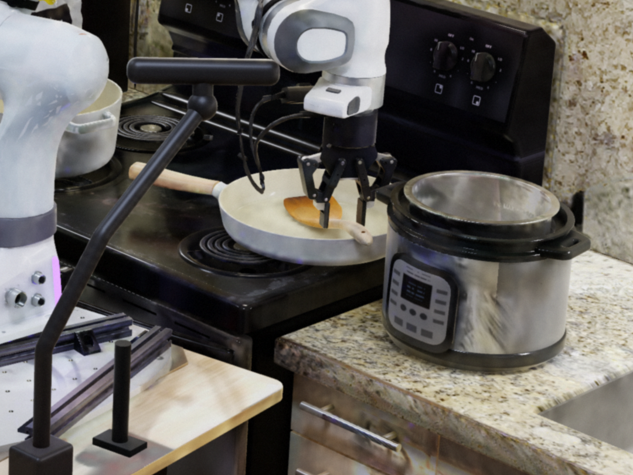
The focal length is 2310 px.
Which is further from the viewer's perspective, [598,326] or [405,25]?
[405,25]

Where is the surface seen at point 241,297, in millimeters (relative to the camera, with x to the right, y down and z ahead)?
(-101, 80, 3120)

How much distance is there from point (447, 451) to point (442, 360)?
4.91 inches

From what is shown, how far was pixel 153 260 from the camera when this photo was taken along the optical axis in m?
3.239

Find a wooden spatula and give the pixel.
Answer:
(366, 237)

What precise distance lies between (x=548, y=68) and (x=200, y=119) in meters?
0.962

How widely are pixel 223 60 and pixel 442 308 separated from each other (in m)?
0.560

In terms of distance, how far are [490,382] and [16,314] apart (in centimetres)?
63.3

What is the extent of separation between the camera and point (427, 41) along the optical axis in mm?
3521

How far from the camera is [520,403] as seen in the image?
2.993 metres

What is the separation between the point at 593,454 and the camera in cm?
286.3

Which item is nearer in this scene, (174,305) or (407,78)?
(174,305)

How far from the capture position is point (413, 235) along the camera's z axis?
304.1 centimetres

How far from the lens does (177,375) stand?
2930 mm

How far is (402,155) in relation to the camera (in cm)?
363.9

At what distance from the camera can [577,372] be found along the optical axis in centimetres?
309.5

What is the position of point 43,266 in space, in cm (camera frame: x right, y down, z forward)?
(-34.5, 3.7, 291.2)

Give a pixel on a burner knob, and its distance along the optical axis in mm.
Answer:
(445, 59), 3489 mm
